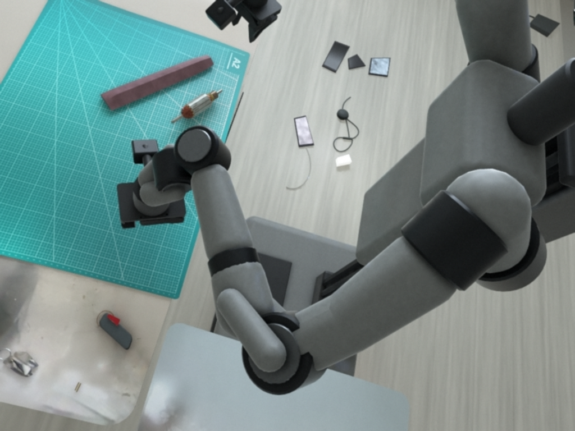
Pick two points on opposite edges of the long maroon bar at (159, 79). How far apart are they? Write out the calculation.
Real size ≈ 25.6 cm
Edge pixels: (105, 102), (211, 59)
Size in the image = sqrt((211 - 105)^2 + (102 - 59)^2) = 114 px
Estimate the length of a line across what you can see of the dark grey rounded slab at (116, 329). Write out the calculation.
Real size ≈ 6.7 cm
Edge pixels: (102, 316), (131, 342)
Size in the image = sqrt((131 - 102)^2 + (342 - 316)^2) = 39 px
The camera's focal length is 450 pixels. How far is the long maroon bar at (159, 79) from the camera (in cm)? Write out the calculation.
Depth = focal length * real size / size in the image = 450 * 25.6 / 114 = 101.1 cm
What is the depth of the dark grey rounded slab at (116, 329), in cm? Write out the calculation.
Depth = focal length * real size / size in the image = 450 * 6.7 / 39 = 77.3 cm
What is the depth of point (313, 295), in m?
1.482
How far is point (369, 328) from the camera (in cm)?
45.7
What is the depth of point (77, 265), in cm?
80.8
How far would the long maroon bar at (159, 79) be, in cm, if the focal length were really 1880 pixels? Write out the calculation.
Depth = focal length * real size / size in the image = 1880 * 25.6 / 114 = 422.2 cm
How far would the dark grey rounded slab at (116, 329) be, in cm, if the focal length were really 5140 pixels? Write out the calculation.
Depth = focal length * real size / size in the image = 5140 * 6.7 / 39 = 883.0 cm
